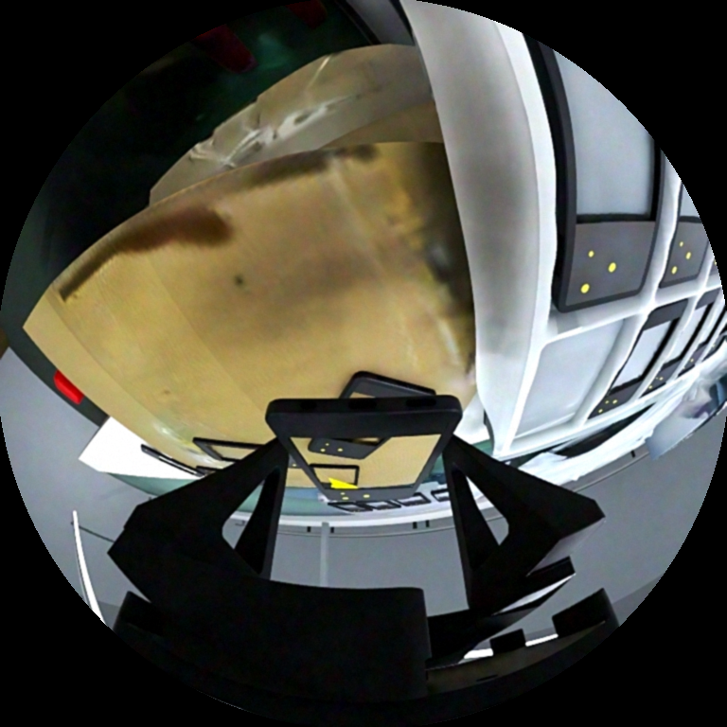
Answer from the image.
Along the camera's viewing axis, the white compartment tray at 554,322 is 0.104 meters out.
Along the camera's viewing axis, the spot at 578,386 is 0.163 meters out.
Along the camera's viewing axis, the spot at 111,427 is 0.336 meters out.
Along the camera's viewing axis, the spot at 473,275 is 0.096 meters out.
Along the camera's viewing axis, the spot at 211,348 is 0.166 meters out.
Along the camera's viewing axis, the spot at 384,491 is 0.176 meters out.
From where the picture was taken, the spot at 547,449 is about 0.368 meters away.
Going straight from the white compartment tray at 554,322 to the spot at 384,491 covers 0.162 meters.
